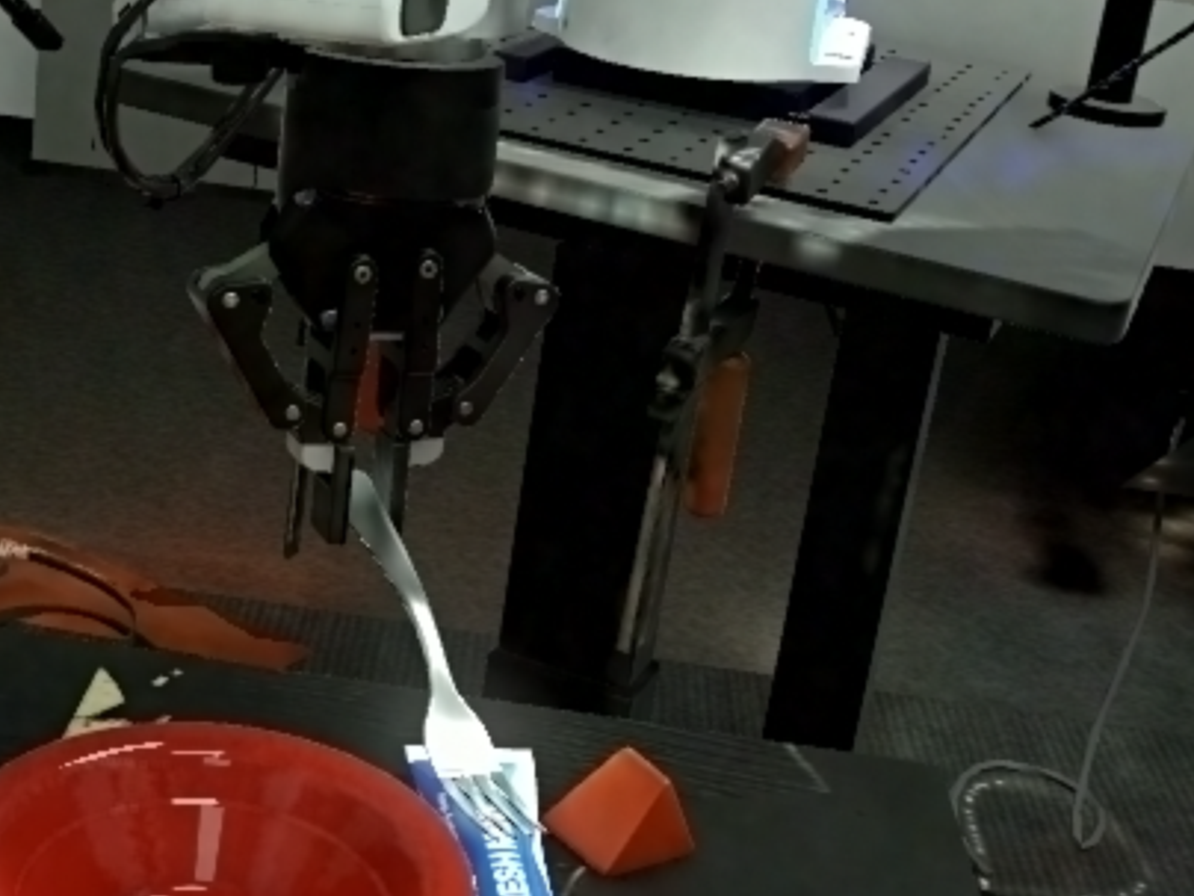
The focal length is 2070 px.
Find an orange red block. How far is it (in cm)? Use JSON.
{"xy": [645, 823], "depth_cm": 79.0}
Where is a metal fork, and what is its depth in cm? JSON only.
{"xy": [447, 720], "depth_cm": 66.9}
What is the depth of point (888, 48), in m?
1.380
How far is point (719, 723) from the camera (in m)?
2.369
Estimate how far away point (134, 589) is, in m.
2.524
